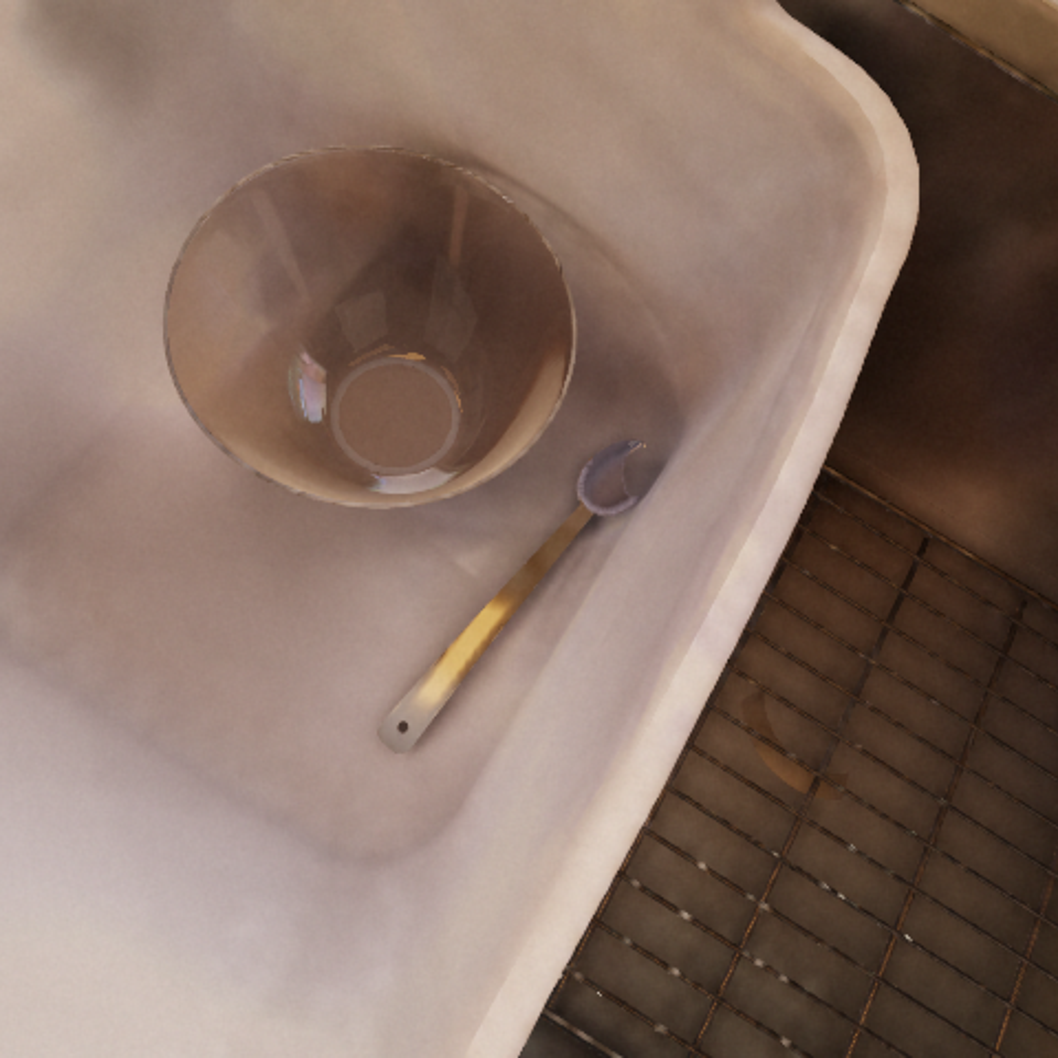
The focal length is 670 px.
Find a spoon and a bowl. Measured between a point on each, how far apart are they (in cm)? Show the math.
Spoon: at (441, 679), depth ≈ 31.9 cm
Bowl: at (274, 267), depth ≈ 31.4 cm
Gap across the image ≈ 20.9 cm
Depth gap = 31.9 - 31.4 = 0.5 cm
Total distance = sqrt(gap across the image^2 + depth gap^2) = sqrt(20.9^2 + 0.5^2) = 20.9 cm
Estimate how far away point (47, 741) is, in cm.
24.9
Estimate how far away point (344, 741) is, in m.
0.319
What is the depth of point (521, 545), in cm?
35.7
